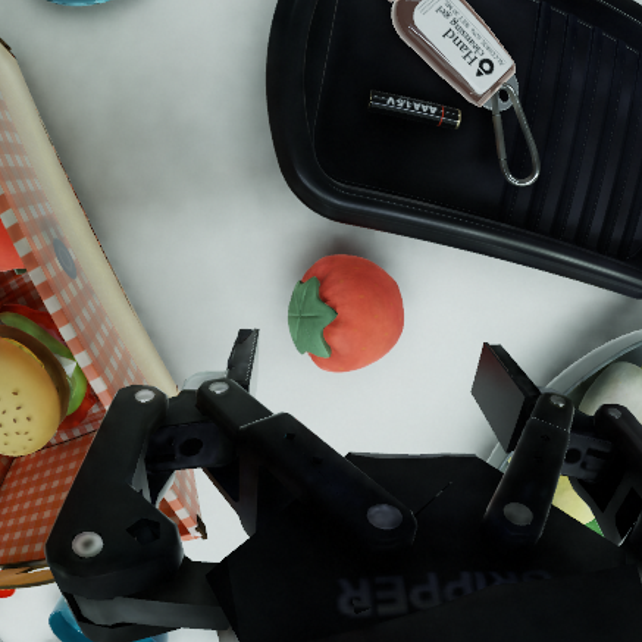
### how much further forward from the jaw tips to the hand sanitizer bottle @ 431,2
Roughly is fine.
Estimated 5cm.

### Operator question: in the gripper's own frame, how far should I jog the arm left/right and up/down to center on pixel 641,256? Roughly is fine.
The sideways and vertical offset from the gripper's axis to pixel 641,256 is 18cm to the right and 3cm up.

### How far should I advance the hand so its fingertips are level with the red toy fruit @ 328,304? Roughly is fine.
About 3cm along the axis.

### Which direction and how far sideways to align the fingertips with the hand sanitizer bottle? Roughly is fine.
Roughly 3cm to the right for the hand sanitizer bottle.

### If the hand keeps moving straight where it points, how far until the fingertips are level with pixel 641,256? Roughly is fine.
About 7cm, forward only.

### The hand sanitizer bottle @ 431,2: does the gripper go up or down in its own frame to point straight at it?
For pointing at the hand sanitizer bottle @ 431,2, the required vertical shift in the gripper's frame is up.

